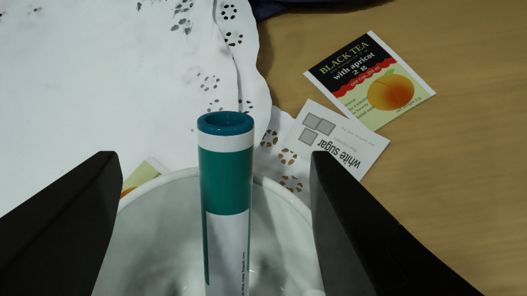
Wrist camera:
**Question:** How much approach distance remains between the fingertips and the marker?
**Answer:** 2.1cm

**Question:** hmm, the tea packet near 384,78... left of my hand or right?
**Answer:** Right

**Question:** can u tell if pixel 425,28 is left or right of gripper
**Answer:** Right

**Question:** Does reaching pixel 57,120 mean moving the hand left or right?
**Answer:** Left

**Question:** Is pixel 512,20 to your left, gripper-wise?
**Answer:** No

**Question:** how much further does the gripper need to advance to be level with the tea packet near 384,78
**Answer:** 16.9cm

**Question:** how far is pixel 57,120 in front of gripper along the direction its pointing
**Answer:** 15.4cm

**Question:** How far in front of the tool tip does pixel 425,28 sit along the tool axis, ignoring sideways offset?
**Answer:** 20.8cm

